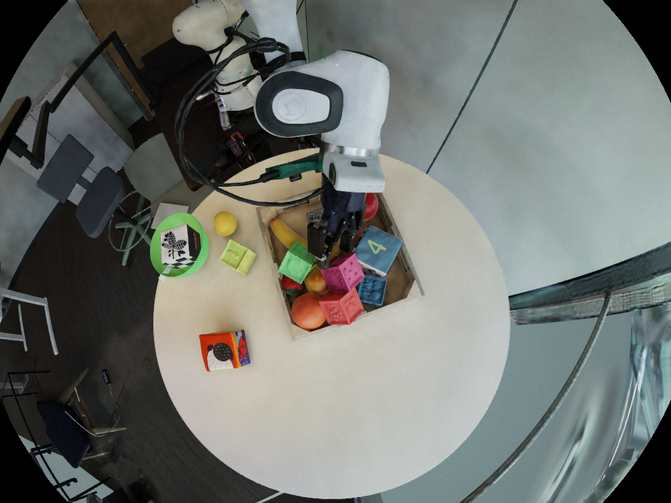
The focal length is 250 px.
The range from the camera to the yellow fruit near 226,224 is 0.535 m.
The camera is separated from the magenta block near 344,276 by 0.448 m.
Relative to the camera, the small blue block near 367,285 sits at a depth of 0.492 m.
